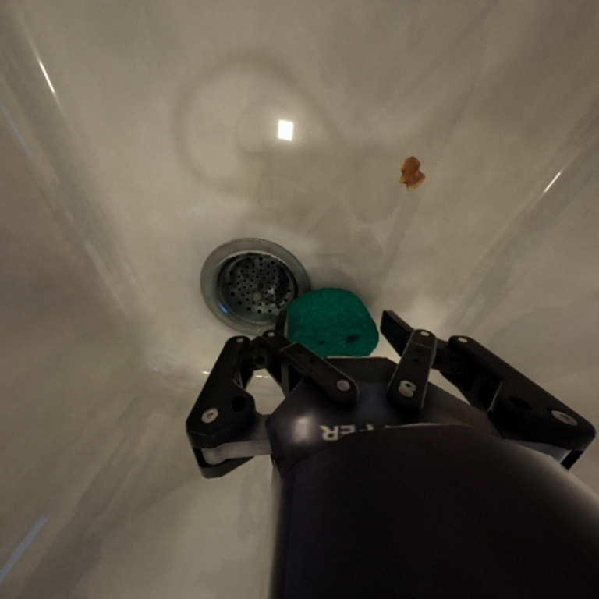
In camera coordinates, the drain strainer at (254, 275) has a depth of 192 mm.
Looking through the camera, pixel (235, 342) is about 106 mm away.
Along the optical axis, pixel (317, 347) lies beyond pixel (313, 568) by 134 mm.
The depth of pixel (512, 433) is 66 mm.
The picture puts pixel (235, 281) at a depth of 196 mm.
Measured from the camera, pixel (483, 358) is 91 mm away.
